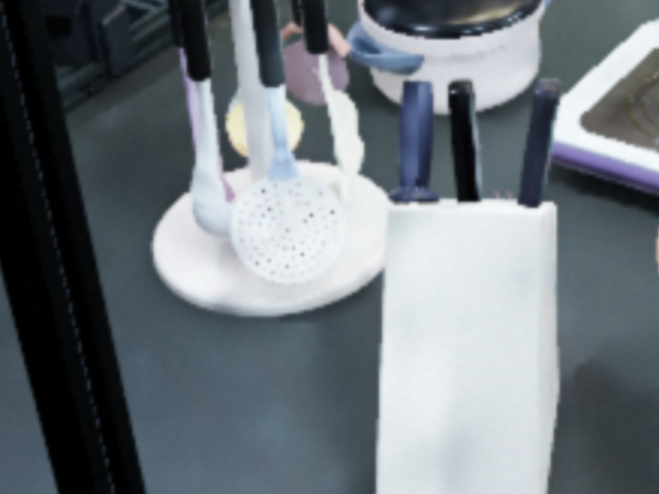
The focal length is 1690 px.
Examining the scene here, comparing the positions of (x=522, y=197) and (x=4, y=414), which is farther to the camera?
(x=4, y=414)

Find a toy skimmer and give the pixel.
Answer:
[266,10]

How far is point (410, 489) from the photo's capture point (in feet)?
2.422

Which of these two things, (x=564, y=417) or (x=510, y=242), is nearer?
(x=510, y=242)

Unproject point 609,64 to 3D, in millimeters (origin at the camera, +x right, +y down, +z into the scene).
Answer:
(168, -109, 1010)

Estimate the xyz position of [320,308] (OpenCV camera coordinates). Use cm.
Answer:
(-0.5, 3.3, 90.0)

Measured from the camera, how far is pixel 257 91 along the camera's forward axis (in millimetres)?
886

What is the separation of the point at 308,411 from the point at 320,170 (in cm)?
20.1

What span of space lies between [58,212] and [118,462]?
0.096m

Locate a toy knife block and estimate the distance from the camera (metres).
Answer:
(473,368), 0.729 metres

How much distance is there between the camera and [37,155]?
464 millimetres

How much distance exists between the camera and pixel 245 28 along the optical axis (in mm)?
864

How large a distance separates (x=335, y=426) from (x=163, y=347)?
0.114 m

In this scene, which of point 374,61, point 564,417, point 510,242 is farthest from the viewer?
point 374,61

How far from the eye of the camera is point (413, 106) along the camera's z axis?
73.8 centimetres

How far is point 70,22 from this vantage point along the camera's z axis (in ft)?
3.558

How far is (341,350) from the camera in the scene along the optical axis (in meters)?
0.870

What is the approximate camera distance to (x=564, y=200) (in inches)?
37.77

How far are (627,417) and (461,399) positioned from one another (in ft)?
0.382
